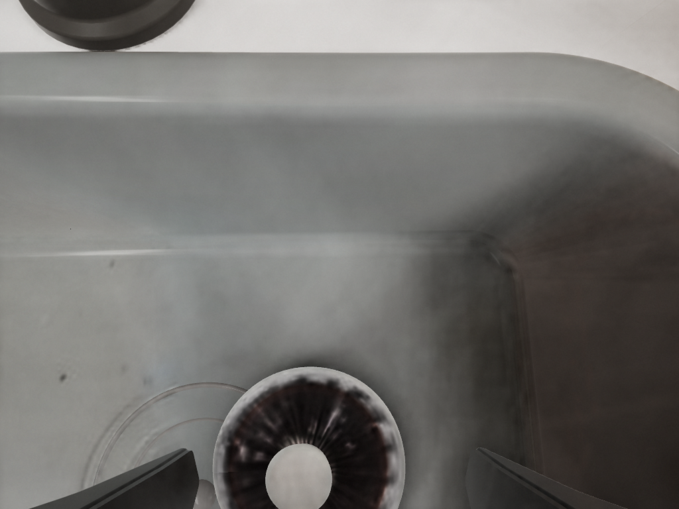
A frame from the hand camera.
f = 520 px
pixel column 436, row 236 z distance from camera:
6.0 in
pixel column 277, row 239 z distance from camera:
6.1 in
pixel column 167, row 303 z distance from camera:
6.0 in
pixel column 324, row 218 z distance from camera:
5.6 in
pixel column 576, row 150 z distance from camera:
4.0 in
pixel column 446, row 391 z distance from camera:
5.7 in
